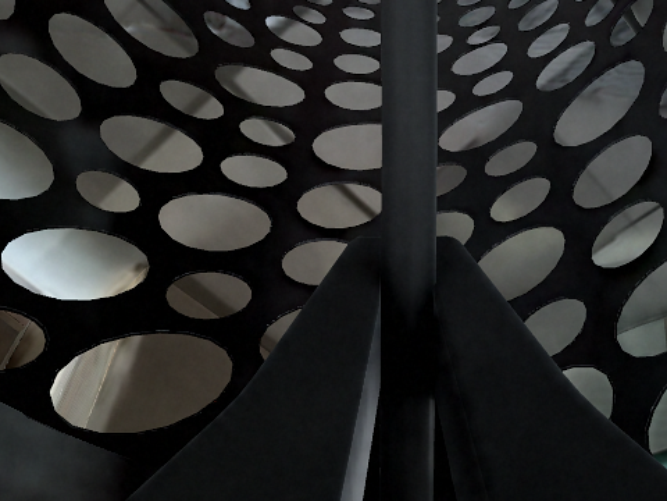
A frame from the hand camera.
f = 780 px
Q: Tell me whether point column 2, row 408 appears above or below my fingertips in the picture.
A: below
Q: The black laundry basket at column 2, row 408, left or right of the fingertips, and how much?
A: 12.4 cm to the left
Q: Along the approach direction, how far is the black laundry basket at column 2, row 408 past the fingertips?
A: 9.2 cm
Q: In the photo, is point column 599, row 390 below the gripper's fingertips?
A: yes
